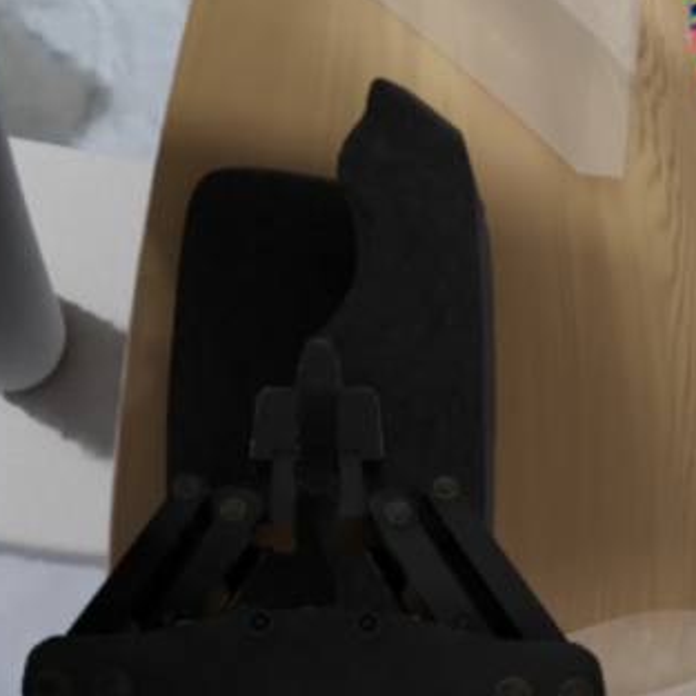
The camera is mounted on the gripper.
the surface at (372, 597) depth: 143 millimetres
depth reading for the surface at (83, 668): 80 millimetres
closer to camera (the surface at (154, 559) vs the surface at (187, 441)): The surface at (154, 559)
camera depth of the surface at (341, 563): 137 millimetres
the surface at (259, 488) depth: 112 millimetres
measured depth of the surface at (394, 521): 104 millimetres
